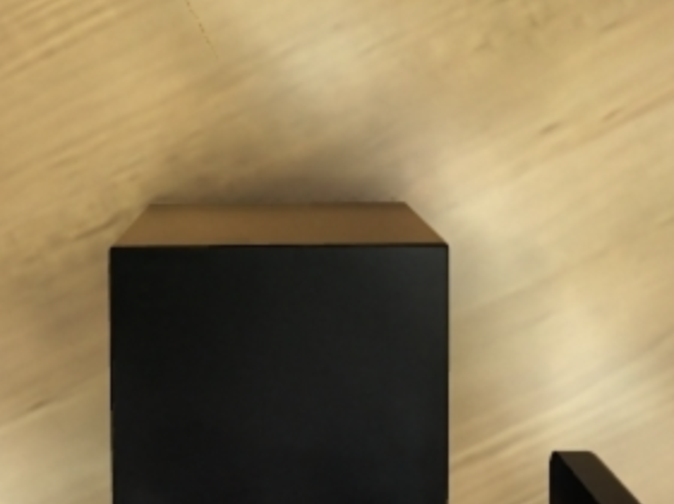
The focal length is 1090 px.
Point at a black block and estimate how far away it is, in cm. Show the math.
Location: (317, 382)
Edge pixels: (110, 388), (447, 388)
Span in the image = 447 - 110 = 337 px
Actual span ≈ 6.5 cm
Distance from the camera = focal length * actual span / span in the image = 1090 * 6.5 / 337 = 21.0 cm
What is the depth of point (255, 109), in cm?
27.6
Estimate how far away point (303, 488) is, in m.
0.212
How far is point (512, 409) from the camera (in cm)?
28.1
